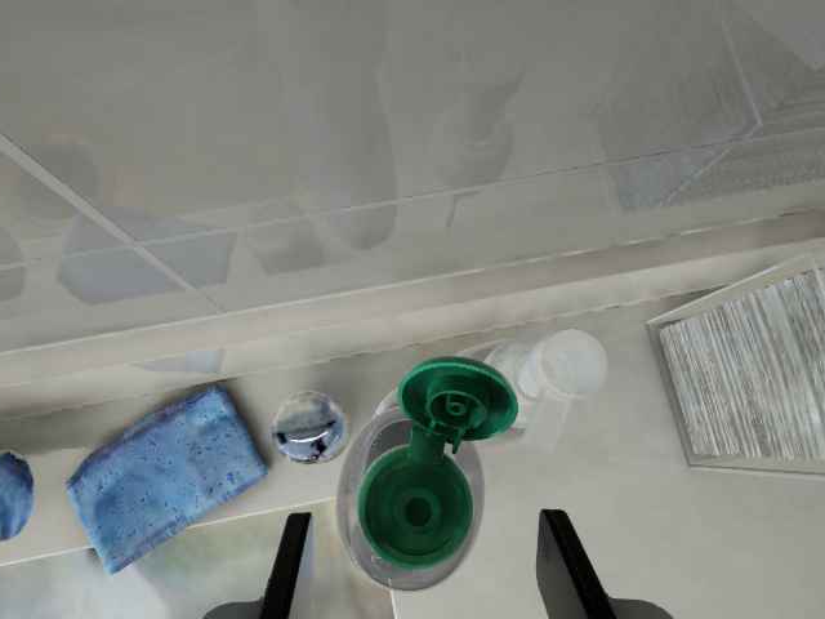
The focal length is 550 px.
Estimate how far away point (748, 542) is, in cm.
35.0
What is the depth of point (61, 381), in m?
0.28
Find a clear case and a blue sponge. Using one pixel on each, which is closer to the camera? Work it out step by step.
Clear case: at (727, 381), depth ≈ 30.7 cm
Blue sponge: at (156, 499), depth ≈ 34.0 cm
Depths: 30.7 < 34.0
Closer to the camera: clear case
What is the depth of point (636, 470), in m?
0.36
